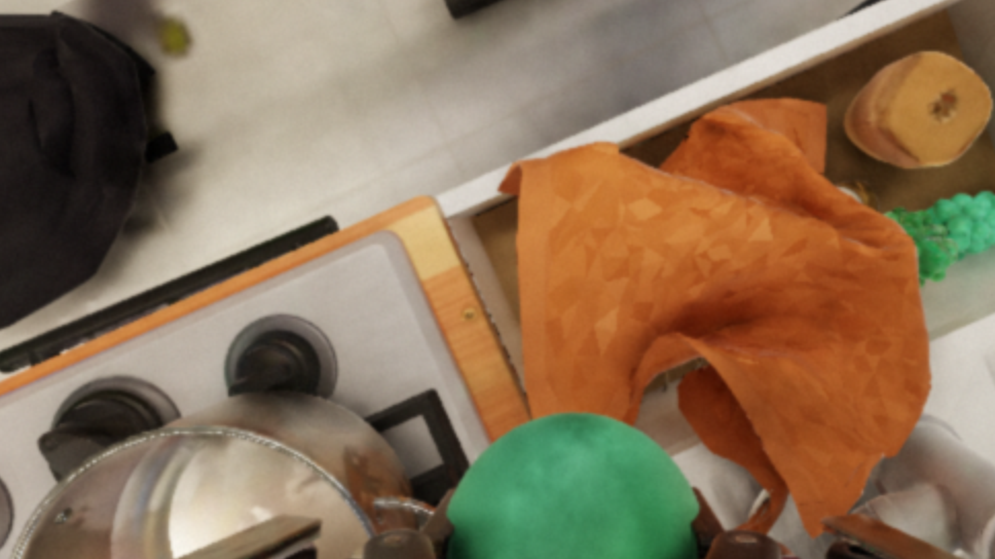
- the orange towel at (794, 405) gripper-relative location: right by 3.4 inches, up by 0.6 inches and forward by 3.5 inches
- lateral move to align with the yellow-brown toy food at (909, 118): right by 6.9 inches
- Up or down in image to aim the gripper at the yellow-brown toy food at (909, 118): up
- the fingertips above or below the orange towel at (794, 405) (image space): below
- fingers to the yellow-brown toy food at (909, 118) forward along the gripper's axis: 6.2 inches
